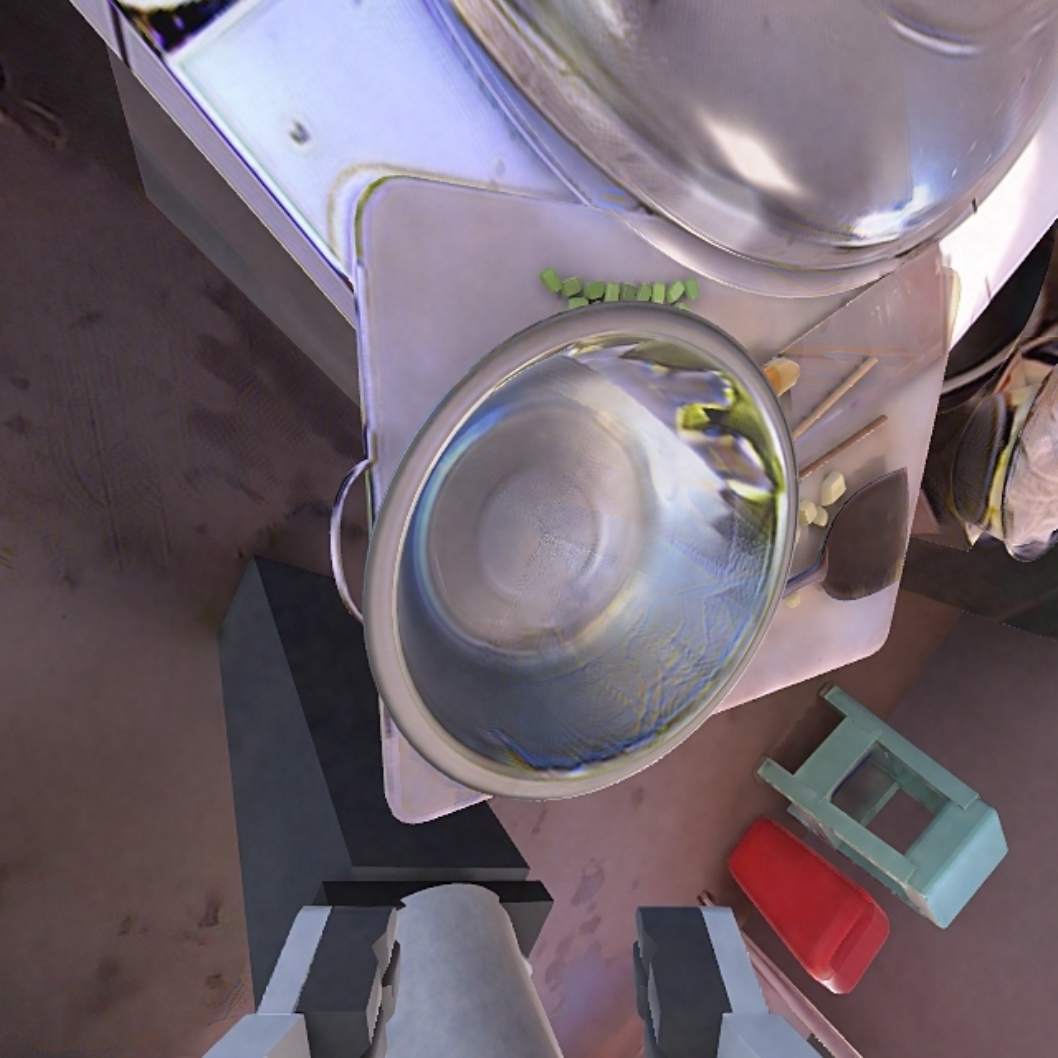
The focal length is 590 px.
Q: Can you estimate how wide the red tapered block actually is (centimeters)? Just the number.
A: 24.2
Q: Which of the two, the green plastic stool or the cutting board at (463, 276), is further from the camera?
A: green plastic stool
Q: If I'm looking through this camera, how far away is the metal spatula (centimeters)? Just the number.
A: 50.3
